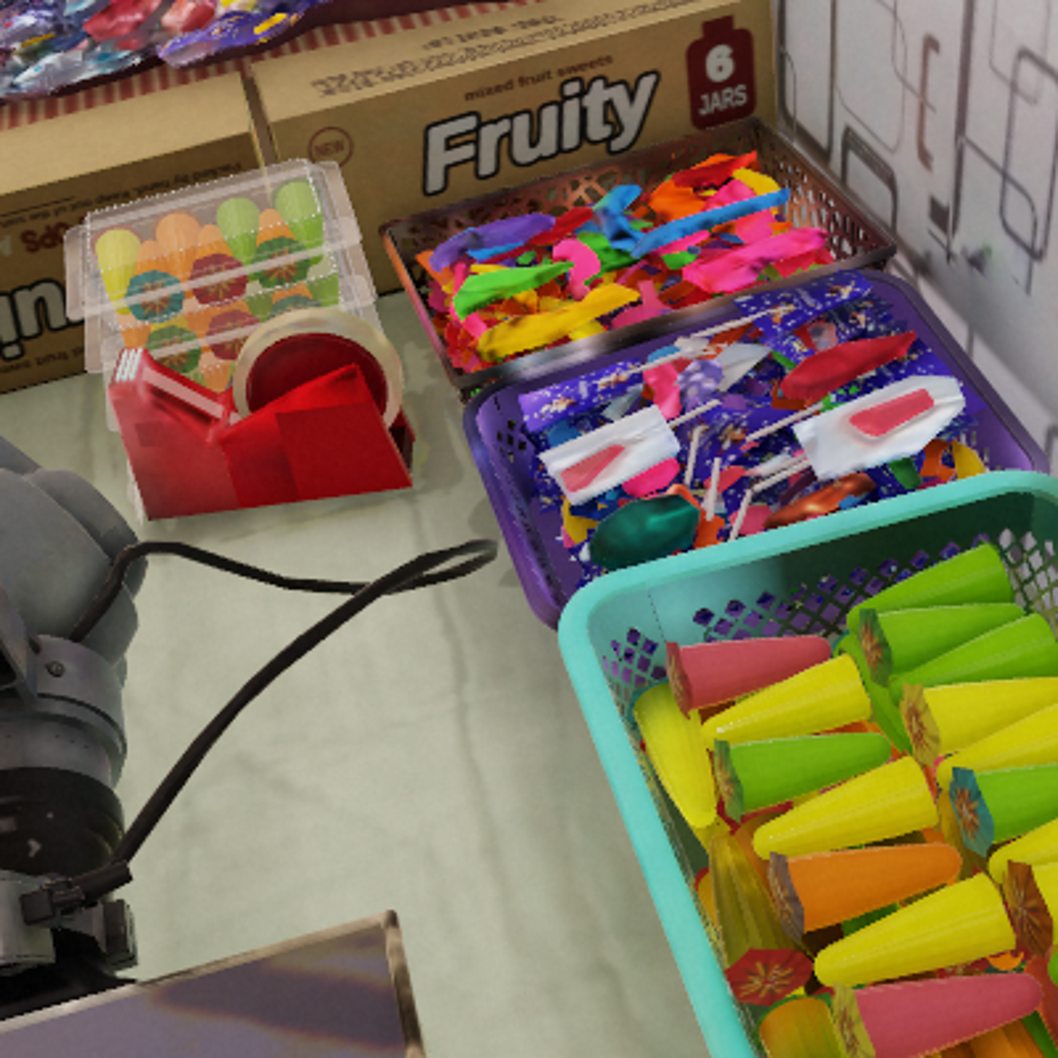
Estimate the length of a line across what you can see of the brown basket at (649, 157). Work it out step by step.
Physical span ≈ 27.1 cm
Edge pixels: (418, 318), (830, 182)
Apparent span = sqrt((830 - 418)^2 + (318 - 182)^2) = 434 px
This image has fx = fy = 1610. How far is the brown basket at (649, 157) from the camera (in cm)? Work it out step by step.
Distance = focal length * physical span / apparent span = 1610 * 27.1 / 434 = 100.5 cm
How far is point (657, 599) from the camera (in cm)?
70.5
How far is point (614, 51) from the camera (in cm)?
100.8
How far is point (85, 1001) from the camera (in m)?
0.366
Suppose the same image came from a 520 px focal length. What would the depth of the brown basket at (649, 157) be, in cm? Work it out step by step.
Distance = focal length * physical span / apparent span = 520 * 27.1 / 434 = 32.5 cm
